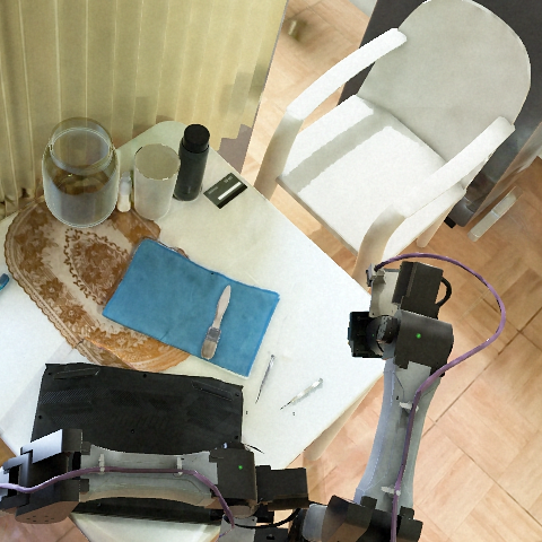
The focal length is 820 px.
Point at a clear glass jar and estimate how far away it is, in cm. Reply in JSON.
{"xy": [89, 185], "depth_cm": 149.8}
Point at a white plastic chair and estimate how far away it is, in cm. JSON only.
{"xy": [428, 88], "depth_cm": 217.2}
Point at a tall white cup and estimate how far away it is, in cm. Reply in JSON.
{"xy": [148, 180], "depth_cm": 153.7}
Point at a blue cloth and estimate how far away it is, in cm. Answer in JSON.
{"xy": [167, 285], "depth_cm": 158.9}
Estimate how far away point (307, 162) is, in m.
2.14
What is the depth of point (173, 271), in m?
1.60
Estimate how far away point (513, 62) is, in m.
1.97
